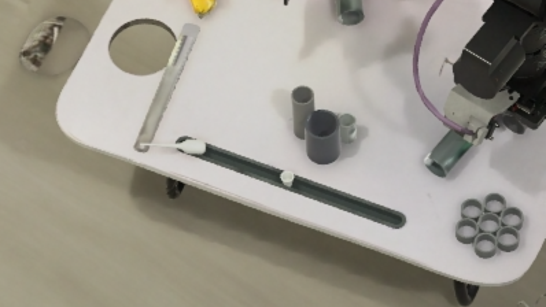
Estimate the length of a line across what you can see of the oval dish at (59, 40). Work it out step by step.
Physical span: about 10.0 cm
Edge pixels: (29, 71), (79, 21)
Span in pixels = sqrt((79 - 29)^2 + (71 - 21)^2) = 71 px
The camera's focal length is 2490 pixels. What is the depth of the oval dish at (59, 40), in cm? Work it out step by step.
Distance = focal length * physical span / span in pixels = 2490 * 10.0 / 71 = 350.7 cm
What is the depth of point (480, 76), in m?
2.686
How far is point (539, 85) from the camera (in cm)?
278.7
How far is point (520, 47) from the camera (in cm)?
270.2
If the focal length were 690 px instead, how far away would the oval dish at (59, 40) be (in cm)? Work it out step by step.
Distance = focal length * physical span / span in pixels = 690 * 10.0 / 71 = 97.2 cm
